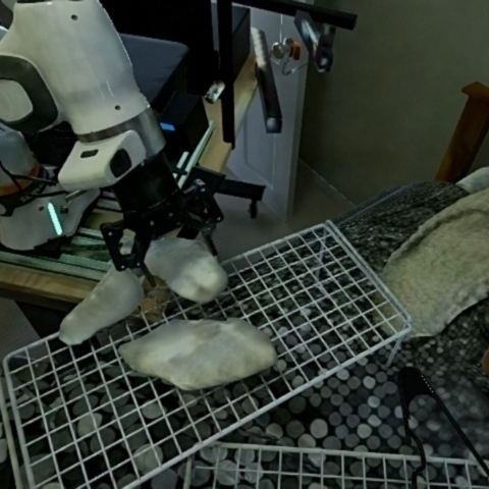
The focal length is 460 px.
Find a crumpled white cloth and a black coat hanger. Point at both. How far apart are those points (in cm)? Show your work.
Crumpled white cloth: pixel (182, 359), depth: about 60.3 cm
Black coat hanger: pixel (406, 390), depth: about 64.7 cm
Offset across the image: about 31.3 cm
Depth offset = 64.7 - 60.3 = 4.4 cm
Straight-line distance = sqrt(offset across the image^2 + depth offset^2) = sqrt(31.3^2 + 4.4^2) = 31.6 cm
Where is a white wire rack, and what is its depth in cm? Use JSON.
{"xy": [191, 459], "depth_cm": 57.3}
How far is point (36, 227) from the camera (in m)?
0.91
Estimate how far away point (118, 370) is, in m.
0.83
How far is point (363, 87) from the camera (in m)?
1.76
